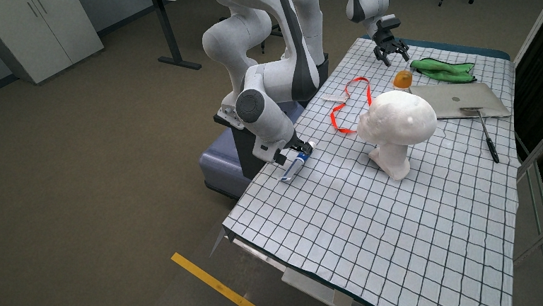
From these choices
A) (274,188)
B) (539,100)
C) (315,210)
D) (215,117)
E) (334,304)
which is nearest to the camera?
(315,210)

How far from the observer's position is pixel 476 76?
1.214 m

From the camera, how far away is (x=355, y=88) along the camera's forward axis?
1.245 metres

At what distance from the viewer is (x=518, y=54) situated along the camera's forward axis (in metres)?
1.524

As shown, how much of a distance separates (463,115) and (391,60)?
0.484 metres

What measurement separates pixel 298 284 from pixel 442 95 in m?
1.052

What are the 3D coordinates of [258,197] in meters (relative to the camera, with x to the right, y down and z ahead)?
(-0.041, 0.141, 0.882)

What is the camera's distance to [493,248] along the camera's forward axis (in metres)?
0.701

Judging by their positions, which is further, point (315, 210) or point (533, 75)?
point (533, 75)

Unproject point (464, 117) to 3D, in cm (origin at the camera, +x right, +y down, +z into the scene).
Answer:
(70.7, -12.8, 103.3)

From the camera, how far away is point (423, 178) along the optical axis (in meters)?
0.874

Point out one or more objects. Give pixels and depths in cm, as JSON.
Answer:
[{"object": "green cloth", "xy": [460, 70], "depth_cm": 123.0}, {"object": "orange dome", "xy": [406, 76], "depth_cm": 118.1}]

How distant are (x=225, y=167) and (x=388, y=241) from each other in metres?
0.921

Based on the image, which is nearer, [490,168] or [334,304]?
[490,168]

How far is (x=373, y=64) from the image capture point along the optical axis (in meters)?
1.371

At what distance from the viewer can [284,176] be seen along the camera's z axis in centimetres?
91.2

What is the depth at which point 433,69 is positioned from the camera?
1225mm

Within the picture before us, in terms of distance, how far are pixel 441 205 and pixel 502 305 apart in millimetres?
262
